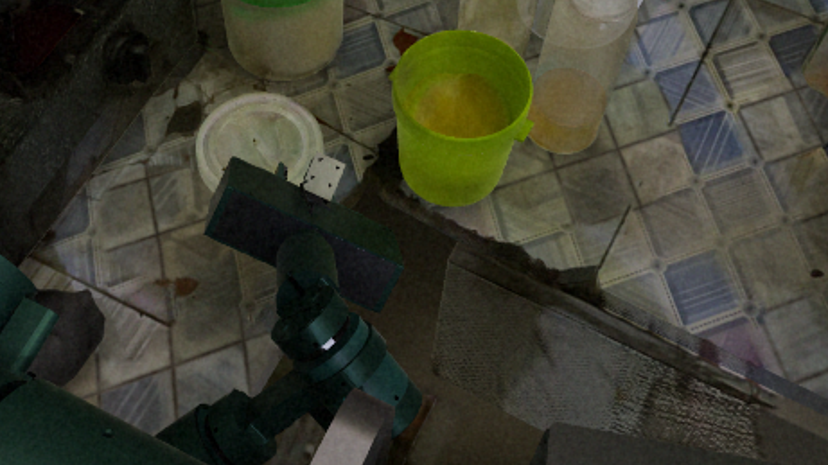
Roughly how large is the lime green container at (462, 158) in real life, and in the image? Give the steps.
Actual size ≈ 16.2 cm
Edges: (454, 30), (475, 200)
Apparent size = √((475 - 454)² + (200 - 30)²) = 171 px
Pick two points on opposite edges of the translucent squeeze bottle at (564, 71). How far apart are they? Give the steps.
Actual size ≈ 7.1 cm
Edges: (537, 64), (613, 84)
Apparent size = √((613 - 537)² + (84 - 64)²) = 79 px
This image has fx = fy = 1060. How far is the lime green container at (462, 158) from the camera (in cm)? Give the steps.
Depth = focal length · actual size / apparent size = 1060 · 16.2 / 171 = 100.4 cm
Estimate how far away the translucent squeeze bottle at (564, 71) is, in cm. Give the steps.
Depth = focal length · actual size / apparent size = 1060 · 7.1 / 79 = 95.3 cm
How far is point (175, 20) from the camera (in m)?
1.05
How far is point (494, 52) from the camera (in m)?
0.97
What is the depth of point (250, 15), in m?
1.02
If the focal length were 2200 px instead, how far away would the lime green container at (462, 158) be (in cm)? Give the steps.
Depth = focal length · actual size / apparent size = 2200 · 16.2 / 171 = 208.4 cm
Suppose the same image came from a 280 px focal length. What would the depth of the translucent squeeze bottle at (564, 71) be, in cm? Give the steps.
Depth = focal length · actual size / apparent size = 280 · 7.1 / 79 = 25.2 cm
